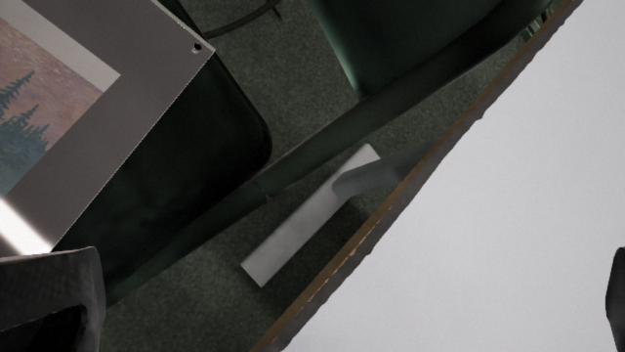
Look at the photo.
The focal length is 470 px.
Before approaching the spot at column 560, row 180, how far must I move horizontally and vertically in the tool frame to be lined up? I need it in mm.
Right 170mm; down 54mm
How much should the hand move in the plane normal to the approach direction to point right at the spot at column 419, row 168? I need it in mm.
Right 65mm; down 42mm
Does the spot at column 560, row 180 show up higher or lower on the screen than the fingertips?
Higher
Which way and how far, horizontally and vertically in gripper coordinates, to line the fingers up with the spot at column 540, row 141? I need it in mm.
Right 155mm; down 27mm
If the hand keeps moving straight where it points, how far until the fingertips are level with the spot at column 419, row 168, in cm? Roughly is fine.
23cm
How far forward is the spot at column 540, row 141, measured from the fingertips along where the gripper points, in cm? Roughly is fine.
25cm
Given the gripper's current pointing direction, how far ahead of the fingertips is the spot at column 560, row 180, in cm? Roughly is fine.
24cm
